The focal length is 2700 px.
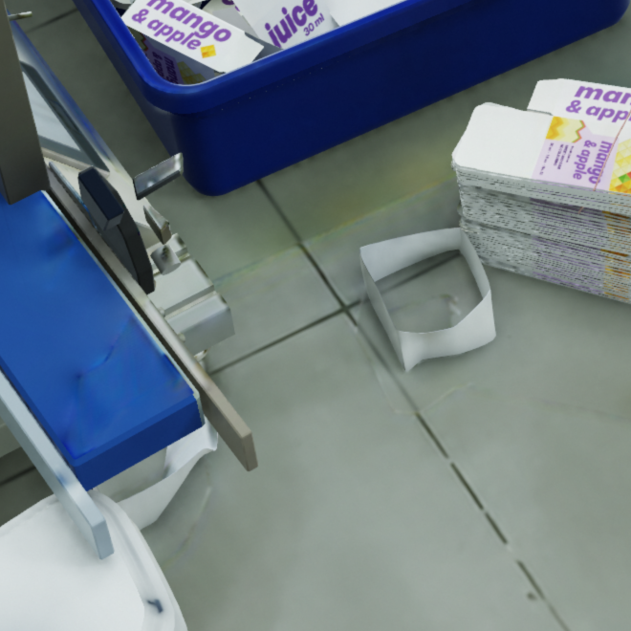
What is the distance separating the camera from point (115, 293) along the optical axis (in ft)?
5.483

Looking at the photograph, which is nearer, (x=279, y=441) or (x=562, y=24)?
(x=279, y=441)

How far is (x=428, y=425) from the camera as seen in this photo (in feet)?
6.430

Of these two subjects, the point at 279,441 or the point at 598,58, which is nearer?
the point at 279,441

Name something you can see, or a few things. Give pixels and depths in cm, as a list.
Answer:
- white paper band (405, 348): 196.9 cm

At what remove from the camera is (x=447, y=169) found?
2104 mm

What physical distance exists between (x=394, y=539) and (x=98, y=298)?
1.131ft

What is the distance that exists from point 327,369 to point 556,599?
0.260 metres

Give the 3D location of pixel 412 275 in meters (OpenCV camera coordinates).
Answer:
(0.073, -0.030, 2.044)

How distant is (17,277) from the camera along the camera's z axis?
5.531 feet

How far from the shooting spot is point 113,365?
163.8 centimetres

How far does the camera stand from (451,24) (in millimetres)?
2068

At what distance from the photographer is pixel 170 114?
2.028 m

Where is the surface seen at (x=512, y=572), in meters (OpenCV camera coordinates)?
(0.137, 0.178, 1.879)

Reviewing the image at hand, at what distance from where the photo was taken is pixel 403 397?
1.977 meters

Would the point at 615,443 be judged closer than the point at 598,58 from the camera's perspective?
Yes

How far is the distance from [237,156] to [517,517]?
37.1cm

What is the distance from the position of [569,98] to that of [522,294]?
15.3 cm
